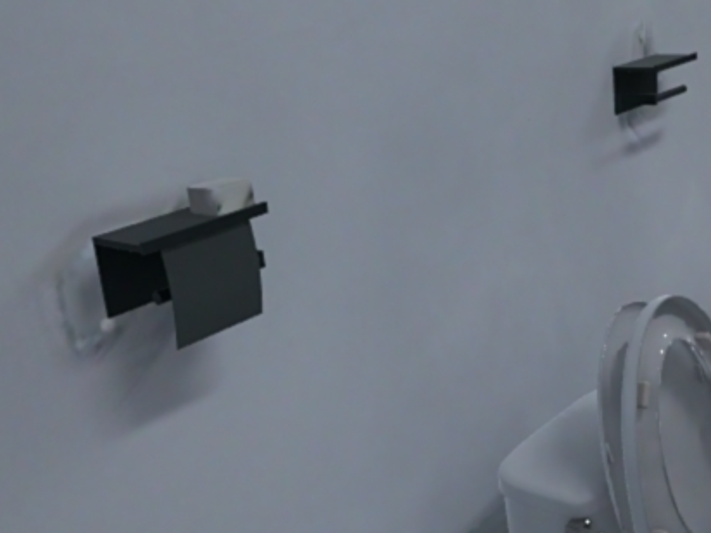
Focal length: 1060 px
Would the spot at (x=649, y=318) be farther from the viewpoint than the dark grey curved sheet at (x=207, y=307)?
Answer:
yes
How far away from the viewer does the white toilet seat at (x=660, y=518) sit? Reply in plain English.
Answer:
The white toilet seat at (x=660, y=518) has a depth from the camera of 4.8ft.
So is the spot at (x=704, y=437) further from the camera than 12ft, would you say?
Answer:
no
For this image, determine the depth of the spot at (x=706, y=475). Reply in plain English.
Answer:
The distance from the camera to the spot at (x=706, y=475) is 5.4ft.
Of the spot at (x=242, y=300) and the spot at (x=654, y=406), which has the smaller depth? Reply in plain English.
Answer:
Between the spot at (x=242, y=300) and the spot at (x=654, y=406), the one more in the foreground is the spot at (x=242, y=300).
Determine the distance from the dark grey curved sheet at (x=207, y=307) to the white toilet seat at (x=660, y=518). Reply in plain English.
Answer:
The distance of the dark grey curved sheet at (x=207, y=307) from the white toilet seat at (x=660, y=518) is about 2.3ft.
